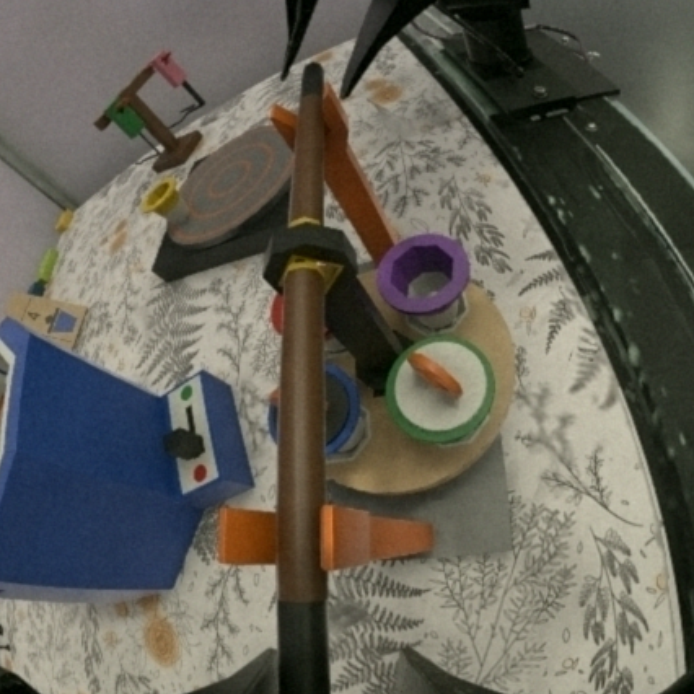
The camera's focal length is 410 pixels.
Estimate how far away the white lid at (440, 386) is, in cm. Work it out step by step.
True span ≈ 3.7 cm
Opposite edges: (394, 386), (486, 386)
Span in the image = 486 - 394 = 92 px
Distance = focal length * true span / span in the image = 410 * 3.7 / 92 = 16.5 cm
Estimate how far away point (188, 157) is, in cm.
52.0
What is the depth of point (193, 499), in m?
0.247
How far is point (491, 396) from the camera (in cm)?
14.8
